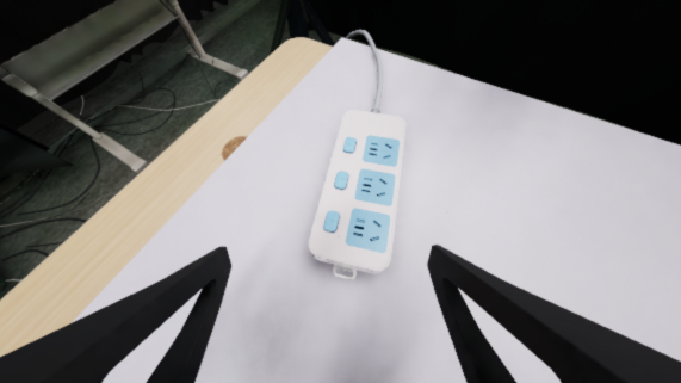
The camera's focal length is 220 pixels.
What forward advance puts the fingertips level with the white power strip at column 352, row 229? (Unit: millimetres) Just the number.
Answer:
70
What forward advance puts the fingertips level with the point at column 556, row 208? (Unit: millimetres) Just the number.
Answer:
103
What forward advance puts the fingertips level with the point at column 375, row 341? (Unit: millimetres) Just the number.
Answer:
19
In the camera on the hand, the point at column 375, row 341 is how much up or down from the gripper center line? (Unit: millimetres) Just the number. Positive means down.
Answer:
+112
Is the closest approach of the TCP's axis to the white power strip at column 352, row 229 within 18 mm? Yes or no?
Answer:
No
Looking at the image, how far left or right of the fingertips is the point at column 375, row 341? (Unit: millimetres) Just the number. Count right as positive.
Answer:
+37
What lateral offset do the fingertips have to make up to be aligned with the point at column 556, row 208? (Unit: millimetres) Just the number. Use signs: + is right.
Answer:
+225
